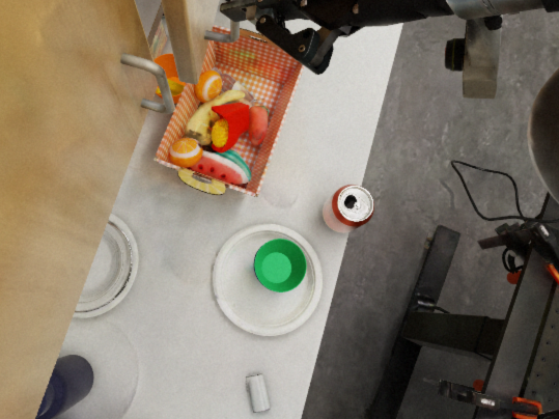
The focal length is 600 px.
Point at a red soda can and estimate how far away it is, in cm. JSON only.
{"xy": [357, 204], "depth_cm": 91.1}
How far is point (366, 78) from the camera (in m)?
1.094
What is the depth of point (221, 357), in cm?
96.2
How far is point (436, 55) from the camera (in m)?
2.032
